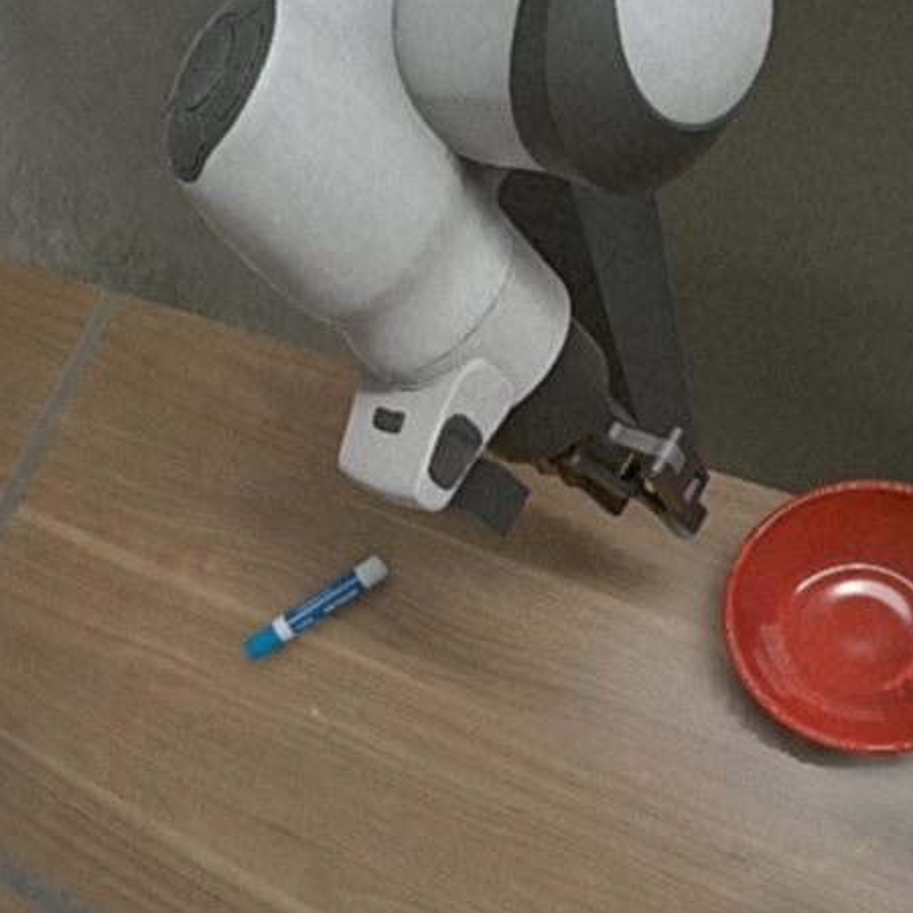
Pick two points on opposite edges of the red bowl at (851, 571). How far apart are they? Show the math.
Real span ≈ 16.4 cm
Edge pixels: (873, 481), (873, 754)
Span in pixels = 754 - 481 = 273 px
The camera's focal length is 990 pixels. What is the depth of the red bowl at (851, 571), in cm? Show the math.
Distance = focal length * real span / span in pixels = 990 * 16.4 / 273 = 59.5 cm
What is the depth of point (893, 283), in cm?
158.0
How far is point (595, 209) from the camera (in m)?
0.914
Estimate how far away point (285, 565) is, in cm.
77.4
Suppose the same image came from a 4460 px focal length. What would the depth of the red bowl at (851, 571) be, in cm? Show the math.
Distance = focal length * real span / span in pixels = 4460 * 16.4 / 273 = 267.9 cm
